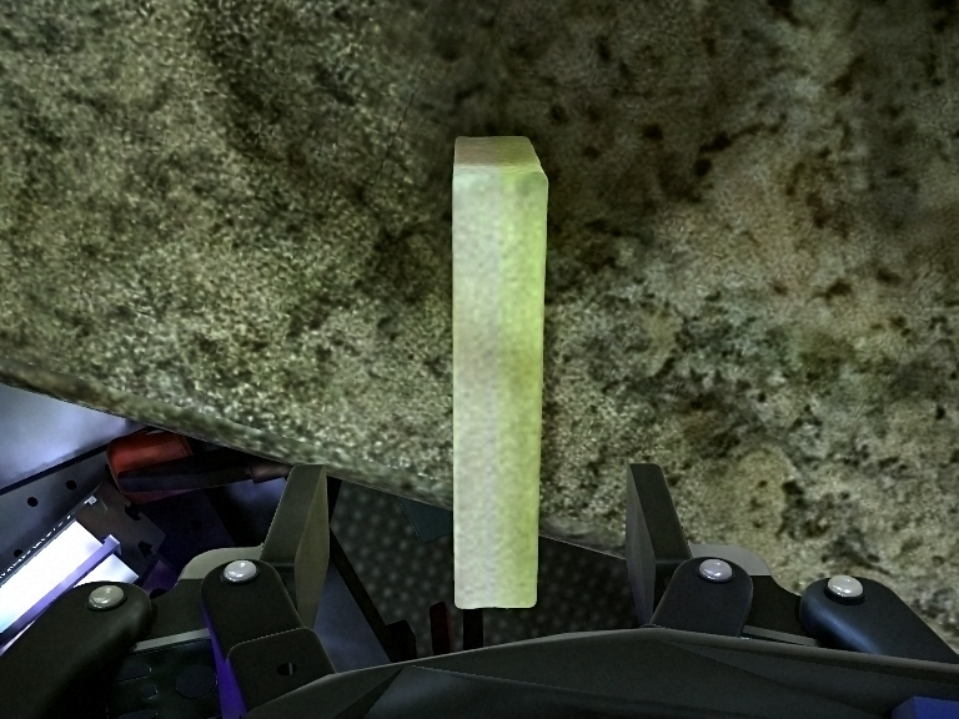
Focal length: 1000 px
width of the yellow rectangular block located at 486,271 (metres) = 0.02
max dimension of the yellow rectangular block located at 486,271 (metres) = 0.12
